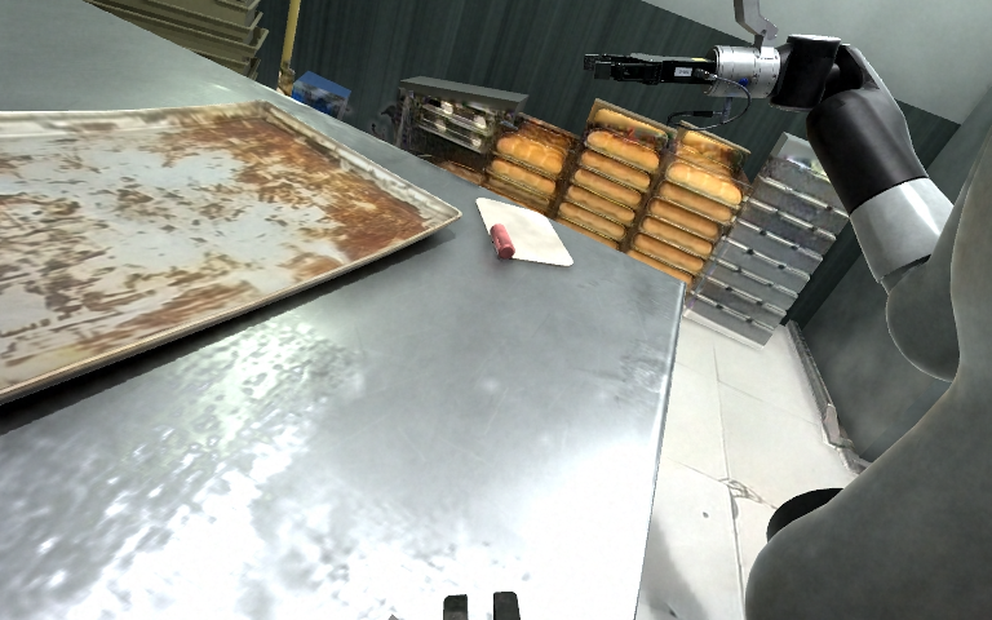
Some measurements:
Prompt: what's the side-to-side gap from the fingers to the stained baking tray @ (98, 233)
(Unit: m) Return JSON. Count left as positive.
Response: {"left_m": 0.265}

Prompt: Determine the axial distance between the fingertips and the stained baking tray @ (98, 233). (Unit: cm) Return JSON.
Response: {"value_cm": 25.1}

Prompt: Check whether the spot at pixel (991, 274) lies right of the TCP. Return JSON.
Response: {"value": true}

